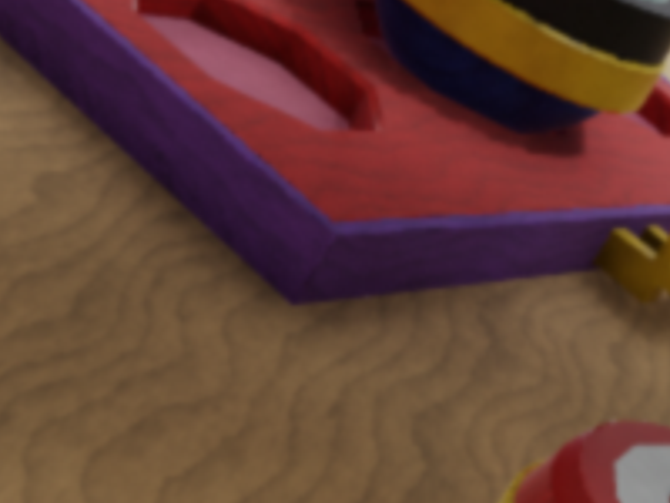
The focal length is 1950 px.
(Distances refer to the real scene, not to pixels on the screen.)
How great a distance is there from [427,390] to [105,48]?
3.56 inches

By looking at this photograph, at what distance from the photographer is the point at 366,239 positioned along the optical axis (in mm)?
359

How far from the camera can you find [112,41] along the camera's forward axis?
376 millimetres

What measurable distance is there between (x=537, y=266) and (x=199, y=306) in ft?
0.370

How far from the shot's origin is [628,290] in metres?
0.444

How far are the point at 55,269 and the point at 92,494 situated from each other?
5.9 centimetres

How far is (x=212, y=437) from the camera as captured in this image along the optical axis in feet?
0.989

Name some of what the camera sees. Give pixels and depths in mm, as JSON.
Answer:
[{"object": "round container", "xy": [427, 35], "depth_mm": 448}]

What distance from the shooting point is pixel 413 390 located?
0.350 m

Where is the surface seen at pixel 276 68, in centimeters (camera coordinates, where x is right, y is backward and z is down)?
(-1.3, -44.1, -4.1)

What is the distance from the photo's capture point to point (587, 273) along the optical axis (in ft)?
1.478

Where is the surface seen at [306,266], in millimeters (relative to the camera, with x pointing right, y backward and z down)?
(-5, -353, 3)

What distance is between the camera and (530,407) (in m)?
0.370

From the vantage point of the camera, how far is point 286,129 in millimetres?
381
